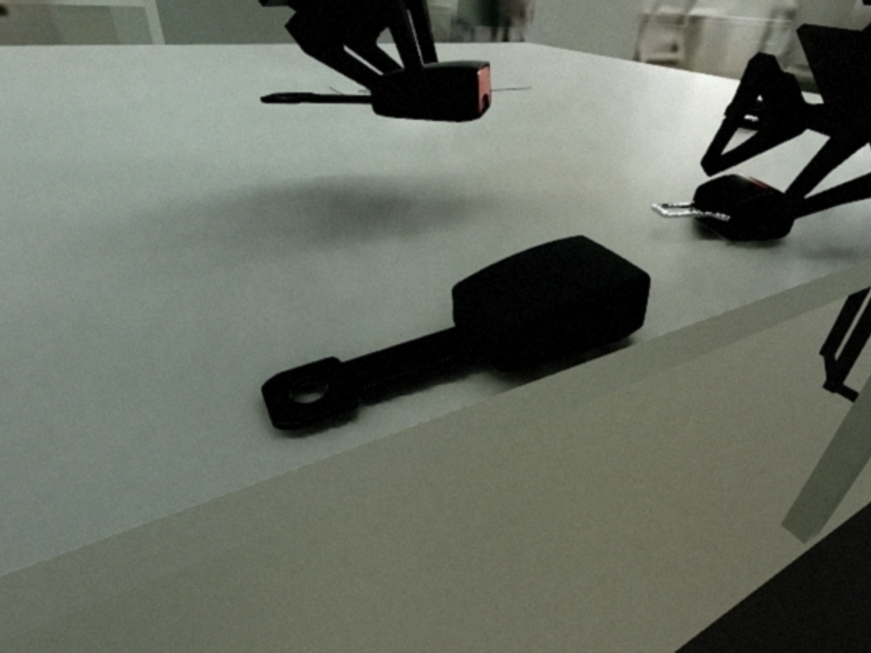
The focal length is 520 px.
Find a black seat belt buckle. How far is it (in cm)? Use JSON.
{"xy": [497, 314], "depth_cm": 20.1}
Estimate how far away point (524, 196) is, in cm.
38.9
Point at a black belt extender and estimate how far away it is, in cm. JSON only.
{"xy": [730, 204], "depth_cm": 32.6}
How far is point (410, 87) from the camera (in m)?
0.324
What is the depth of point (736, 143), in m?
0.561
